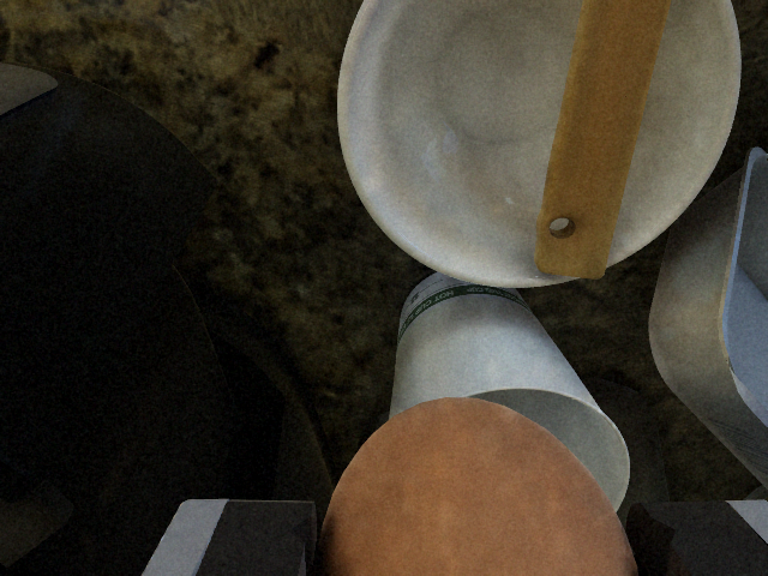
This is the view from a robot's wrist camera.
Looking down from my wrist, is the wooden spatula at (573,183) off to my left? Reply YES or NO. NO
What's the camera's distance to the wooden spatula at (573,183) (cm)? Roughly 21.5cm.
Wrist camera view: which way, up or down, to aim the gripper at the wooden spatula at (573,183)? In the picture, up.
